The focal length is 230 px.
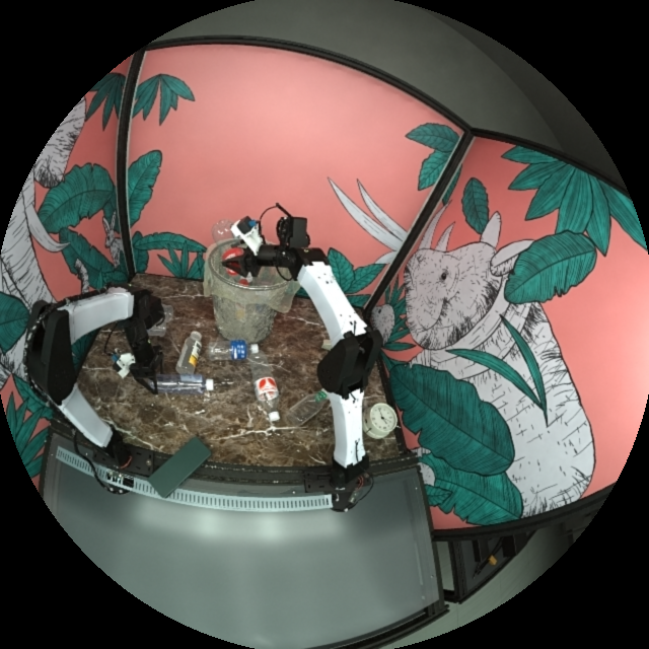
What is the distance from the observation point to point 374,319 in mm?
1134

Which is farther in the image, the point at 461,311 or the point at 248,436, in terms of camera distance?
the point at 461,311

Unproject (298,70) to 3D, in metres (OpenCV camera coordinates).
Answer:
(-0.081, -0.797, 0.391)

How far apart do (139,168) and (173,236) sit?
335 millimetres

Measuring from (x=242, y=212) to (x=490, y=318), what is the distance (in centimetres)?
89.4

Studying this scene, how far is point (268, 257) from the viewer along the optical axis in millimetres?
525

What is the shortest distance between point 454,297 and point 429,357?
0.22 m

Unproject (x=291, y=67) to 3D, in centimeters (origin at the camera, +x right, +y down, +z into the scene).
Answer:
(-10.3, -80.4, 37.9)

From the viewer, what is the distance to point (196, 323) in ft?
2.45

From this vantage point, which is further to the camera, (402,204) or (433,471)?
(402,204)

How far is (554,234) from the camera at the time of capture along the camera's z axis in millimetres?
309

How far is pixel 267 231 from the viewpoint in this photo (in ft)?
2.72

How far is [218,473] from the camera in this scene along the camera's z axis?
460 mm

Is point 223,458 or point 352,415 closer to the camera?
point 352,415

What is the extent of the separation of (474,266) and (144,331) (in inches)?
35.46

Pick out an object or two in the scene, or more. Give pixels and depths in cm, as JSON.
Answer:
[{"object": "clear plastic container", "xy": [297, 417], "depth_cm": 59.9}, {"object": "dark green flat case", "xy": [184, 471], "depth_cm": 41.0}, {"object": "clear bluish plastic bottle", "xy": [195, 381], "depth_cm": 50.2}]

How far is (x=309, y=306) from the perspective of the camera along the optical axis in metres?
1.02

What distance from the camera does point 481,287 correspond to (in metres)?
0.55
